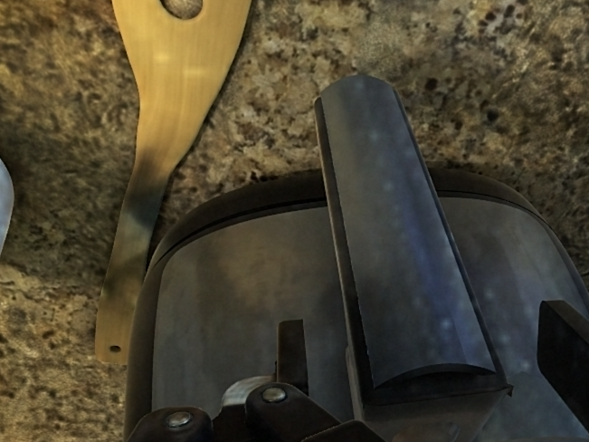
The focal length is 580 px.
1. What's the depth of pixel (78, 24) in this frame?
29.3 centimeters.
2. What's the distance from my viewpoint to pixel (20, 297)?
38.7 centimeters.
3. Quick one: pixel (289, 347) nearer the lens than pixel (91, 132)?
Yes.
4. How far is pixel (20, 297) to pixel (346, 415)?
27.1 centimeters.
5. Pixel (378, 185) or pixel (67, 244): which one is nearer the camera?
Pixel (378, 185).
6. quick q: pixel (346, 415) under 35 centimeters from the cam?
Yes.
